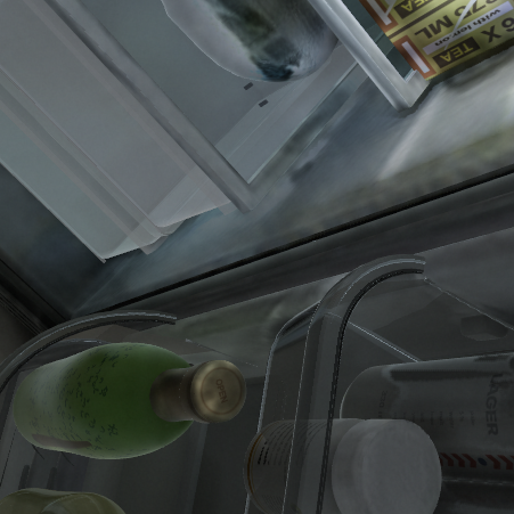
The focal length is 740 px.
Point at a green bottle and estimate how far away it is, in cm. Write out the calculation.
Location: (66, 411)
Edges: (125, 343), (133, 456)
Size in the image = √((133 − 125)² + (456 − 343)²) = 113 px
Real size ≈ 6.2 cm
Depth = focal length × real size ÷ size in the image = 740 × 6.2 ÷ 113 = 40.6 cm
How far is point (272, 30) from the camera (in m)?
0.709
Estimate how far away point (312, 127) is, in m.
0.810
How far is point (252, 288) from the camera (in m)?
0.535
